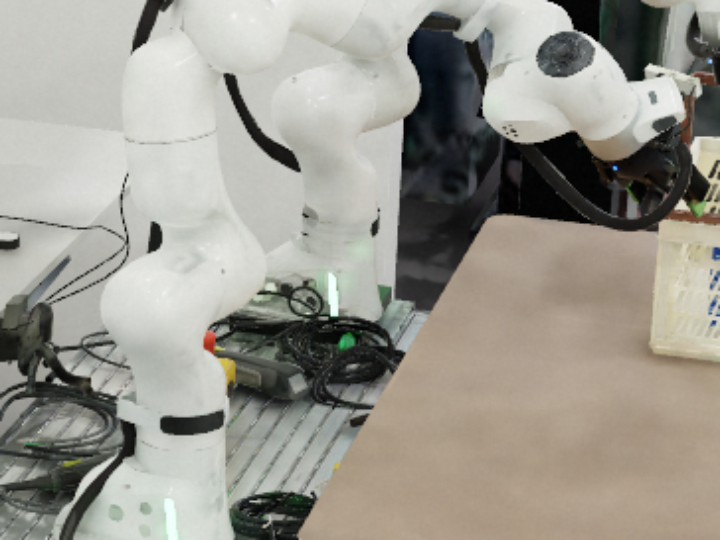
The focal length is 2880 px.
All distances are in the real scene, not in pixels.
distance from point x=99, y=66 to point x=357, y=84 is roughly one hundred thirty centimetres
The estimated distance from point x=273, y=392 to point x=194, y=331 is sixty-eight centimetres.
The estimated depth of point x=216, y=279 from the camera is three hundred forty-four centimetres.
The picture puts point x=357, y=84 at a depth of four hundred seventeen centimetres.
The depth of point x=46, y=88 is five hundred forty-one centimetres.
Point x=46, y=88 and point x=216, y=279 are two hundred five centimetres apart.
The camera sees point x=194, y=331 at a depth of three hundred forty-one centimetres.
